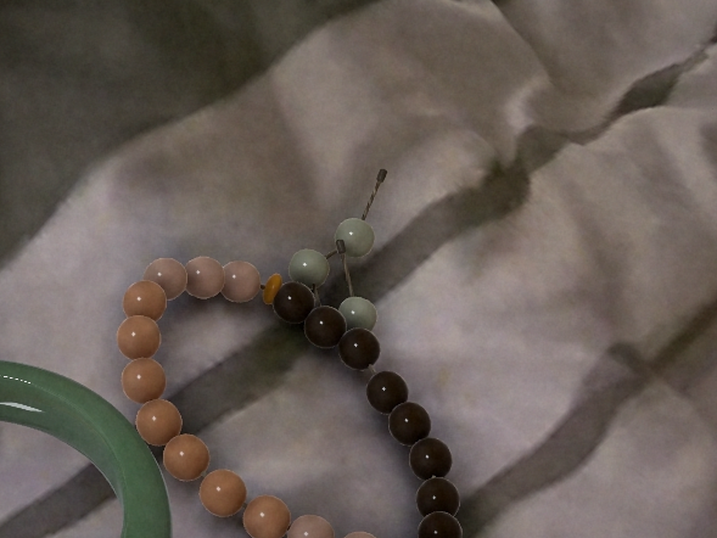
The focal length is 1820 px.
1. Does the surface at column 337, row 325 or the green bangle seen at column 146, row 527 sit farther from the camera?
the surface at column 337, row 325
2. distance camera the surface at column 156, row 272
33.9 cm
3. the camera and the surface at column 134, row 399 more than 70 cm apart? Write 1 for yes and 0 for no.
0
